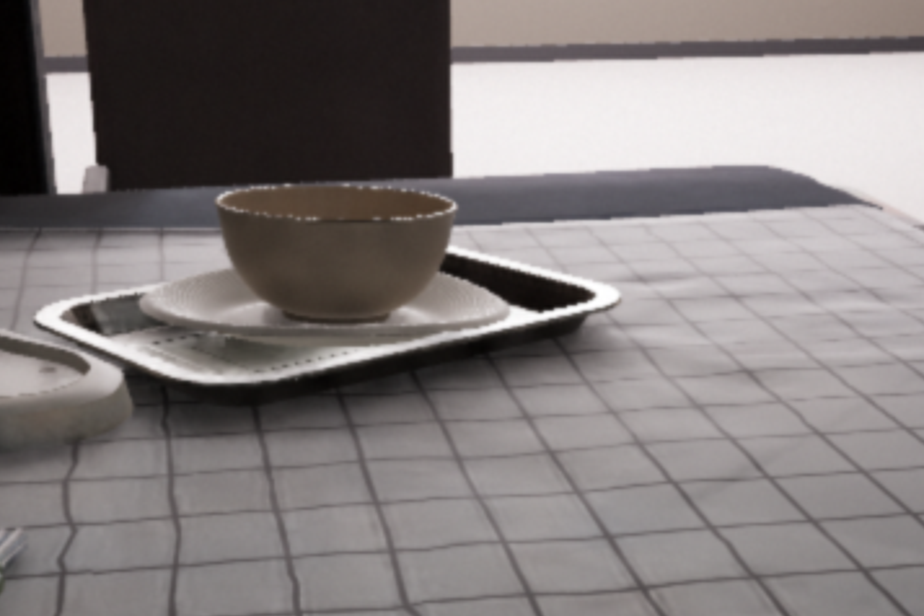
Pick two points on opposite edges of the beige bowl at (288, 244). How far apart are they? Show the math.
Physical span ≈ 10.1 cm
Edges: (230, 256), (445, 256)
Apparent span = 445 - 230 = 215 px
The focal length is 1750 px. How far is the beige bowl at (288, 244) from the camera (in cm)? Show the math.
Depth = focal length · physical span / apparent span = 1750 · 10.1 / 215 = 82.2 cm
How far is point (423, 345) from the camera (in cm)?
78.8
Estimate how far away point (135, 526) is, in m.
0.62
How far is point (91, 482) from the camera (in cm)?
66.9
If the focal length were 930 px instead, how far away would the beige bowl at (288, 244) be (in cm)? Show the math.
Depth = focal length · physical span / apparent span = 930 · 10.1 / 215 = 43.7 cm
